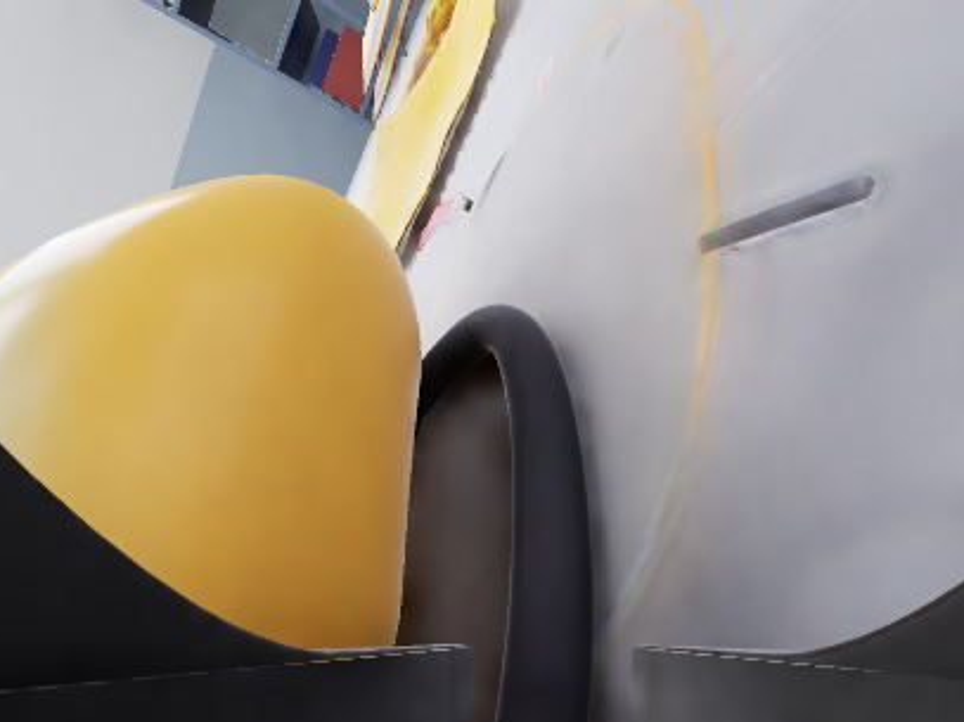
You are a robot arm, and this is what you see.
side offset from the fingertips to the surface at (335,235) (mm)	50 to the left
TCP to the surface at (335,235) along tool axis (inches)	1.9
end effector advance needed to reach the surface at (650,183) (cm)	10.0
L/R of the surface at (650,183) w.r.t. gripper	right
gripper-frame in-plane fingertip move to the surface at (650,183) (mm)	32 to the right, 94 up
